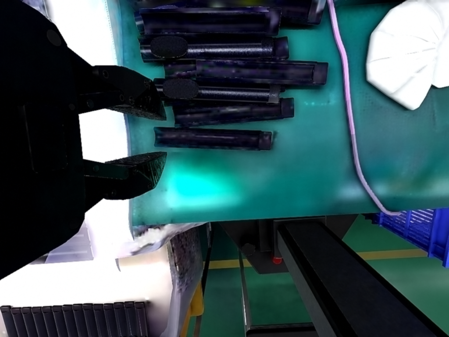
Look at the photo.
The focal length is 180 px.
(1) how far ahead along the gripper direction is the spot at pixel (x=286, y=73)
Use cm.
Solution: 1.1
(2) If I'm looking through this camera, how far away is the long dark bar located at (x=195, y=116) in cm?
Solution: 20.0
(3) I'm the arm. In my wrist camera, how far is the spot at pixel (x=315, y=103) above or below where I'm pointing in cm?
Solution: up by 3.6
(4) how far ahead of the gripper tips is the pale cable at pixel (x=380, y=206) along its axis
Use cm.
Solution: 3.4
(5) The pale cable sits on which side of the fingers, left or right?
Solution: right
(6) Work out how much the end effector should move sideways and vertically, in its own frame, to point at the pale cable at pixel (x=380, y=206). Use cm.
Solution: right by 25.1 and down by 8.1
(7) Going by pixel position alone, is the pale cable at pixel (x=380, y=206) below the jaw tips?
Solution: yes
